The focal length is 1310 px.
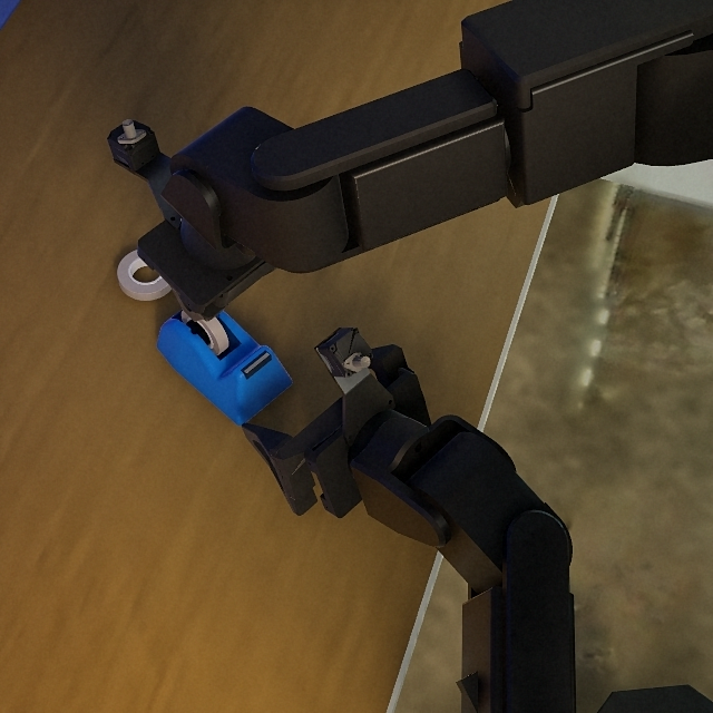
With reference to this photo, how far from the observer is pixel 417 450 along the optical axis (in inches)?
35.17

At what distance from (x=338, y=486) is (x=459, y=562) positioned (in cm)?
10.3

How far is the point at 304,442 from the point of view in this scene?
91.4 centimetres

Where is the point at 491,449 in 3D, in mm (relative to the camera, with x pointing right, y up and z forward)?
(90, -62, 871)

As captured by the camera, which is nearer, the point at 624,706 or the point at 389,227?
the point at 389,227

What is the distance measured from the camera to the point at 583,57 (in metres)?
0.76

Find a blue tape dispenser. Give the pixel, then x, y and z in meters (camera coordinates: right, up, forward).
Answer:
[251, 381], at (-0.081, -0.019, 1.008)

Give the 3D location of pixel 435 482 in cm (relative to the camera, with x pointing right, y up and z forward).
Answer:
(5.1, -8.2, 85.7)

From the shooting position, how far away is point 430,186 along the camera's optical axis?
0.79m

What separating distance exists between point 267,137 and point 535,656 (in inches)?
14.19

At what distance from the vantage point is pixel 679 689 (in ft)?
4.81

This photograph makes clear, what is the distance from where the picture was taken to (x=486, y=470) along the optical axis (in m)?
0.86

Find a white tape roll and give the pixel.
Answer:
[152, 292]

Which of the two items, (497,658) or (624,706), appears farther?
(624,706)

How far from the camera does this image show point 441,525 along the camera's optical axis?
855 mm

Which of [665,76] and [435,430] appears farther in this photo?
[435,430]

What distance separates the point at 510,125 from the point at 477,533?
0.26 metres

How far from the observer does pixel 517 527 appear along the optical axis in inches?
33.21

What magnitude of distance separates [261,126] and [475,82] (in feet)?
0.44
